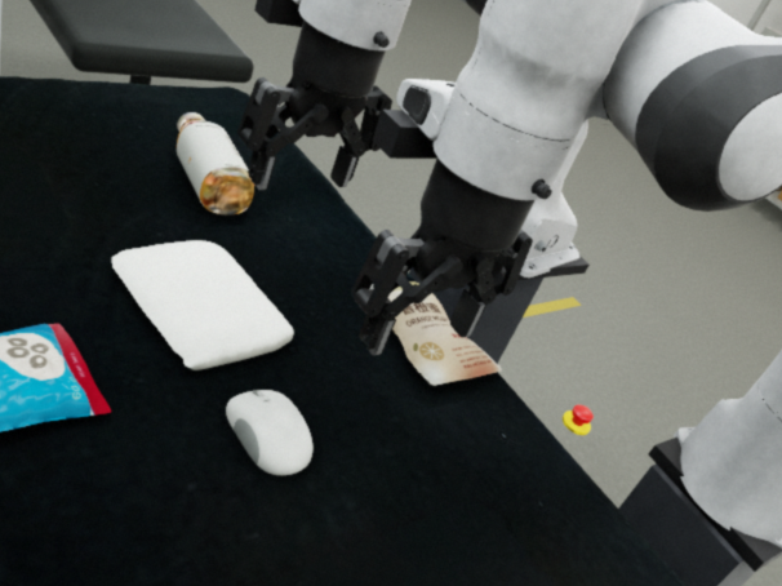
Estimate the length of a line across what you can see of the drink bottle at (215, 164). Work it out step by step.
Physical size ≈ 7.0 cm
Endpoints: (189, 179), (238, 153)
Size in the image = √((238 − 189)² + (179 − 153)²) = 55 px
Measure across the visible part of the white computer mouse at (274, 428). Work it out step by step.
Physical size ≈ 5.9 cm
Endpoints: (244, 447), (300, 413)
Size in the image = √((300 − 244)² + (447 − 413)²) = 66 px
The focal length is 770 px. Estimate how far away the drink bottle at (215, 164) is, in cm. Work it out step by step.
Distance = focal length × physical size / size in the image = 770 × 7.0 / 55 = 98.0 cm
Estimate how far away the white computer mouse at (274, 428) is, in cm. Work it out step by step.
Distance = focal length × physical size / size in the image = 770 × 5.9 / 66 = 68.8 cm
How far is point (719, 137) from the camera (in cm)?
41.3
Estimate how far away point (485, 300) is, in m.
0.62
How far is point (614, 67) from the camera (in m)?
0.48
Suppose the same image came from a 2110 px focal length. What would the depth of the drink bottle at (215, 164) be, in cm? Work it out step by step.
Distance = focal length × physical size / size in the image = 2110 × 7.0 / 55 = 268.5 cm
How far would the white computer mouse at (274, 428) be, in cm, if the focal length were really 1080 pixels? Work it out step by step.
Distance = focal length × physical size / size in the image = 1080 × 5.9 / 66 = 96.5 cm
